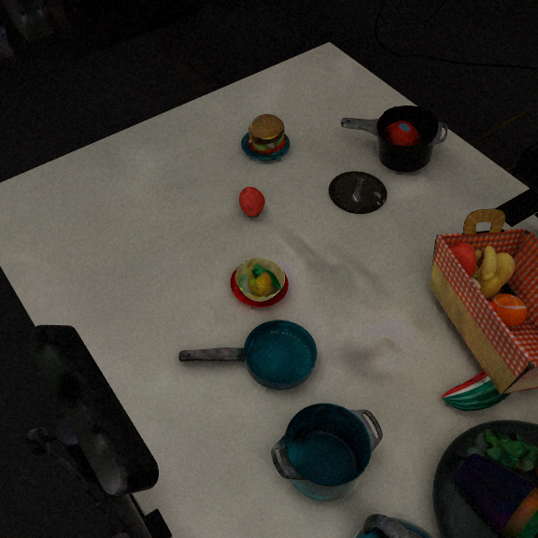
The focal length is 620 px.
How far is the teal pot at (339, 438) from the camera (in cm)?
82.7
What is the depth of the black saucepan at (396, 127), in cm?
119.7
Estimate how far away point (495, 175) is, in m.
1.225
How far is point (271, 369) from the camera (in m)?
0.966
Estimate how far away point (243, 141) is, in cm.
127.5
